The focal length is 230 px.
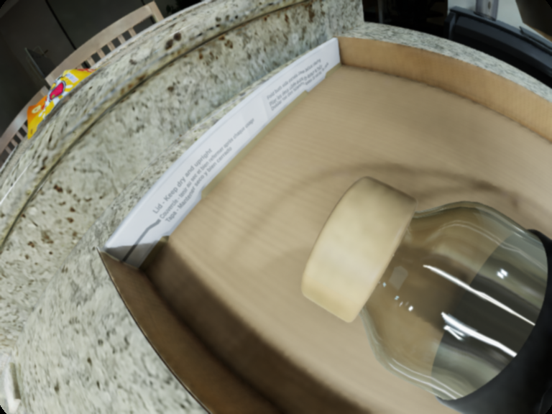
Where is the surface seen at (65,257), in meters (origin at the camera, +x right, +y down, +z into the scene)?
(-0.250, 0.060, 0.195)

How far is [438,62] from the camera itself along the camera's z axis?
17.2 centimetres

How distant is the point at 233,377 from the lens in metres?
0.100

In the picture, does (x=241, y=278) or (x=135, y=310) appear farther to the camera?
(x=241, y=278)

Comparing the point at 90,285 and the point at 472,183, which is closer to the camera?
the point at 472,183

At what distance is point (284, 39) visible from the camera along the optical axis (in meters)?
0.268

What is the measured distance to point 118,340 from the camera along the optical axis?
0.130 metres

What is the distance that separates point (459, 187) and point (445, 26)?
114.9 centimetres

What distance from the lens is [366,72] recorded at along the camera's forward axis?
23.2 cm

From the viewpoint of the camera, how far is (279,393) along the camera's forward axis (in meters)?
0.094

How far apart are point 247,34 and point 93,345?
36.1 cm

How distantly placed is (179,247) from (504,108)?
33.9cm

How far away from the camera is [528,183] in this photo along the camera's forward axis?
0.109 m

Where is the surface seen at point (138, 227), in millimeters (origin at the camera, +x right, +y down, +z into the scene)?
(-97, 14, 145)

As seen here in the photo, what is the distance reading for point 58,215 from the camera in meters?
0.173

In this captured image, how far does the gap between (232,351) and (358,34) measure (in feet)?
1.535

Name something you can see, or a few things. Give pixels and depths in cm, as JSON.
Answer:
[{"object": "yellow snack packet", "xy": [56, 93], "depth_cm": 13.7}]
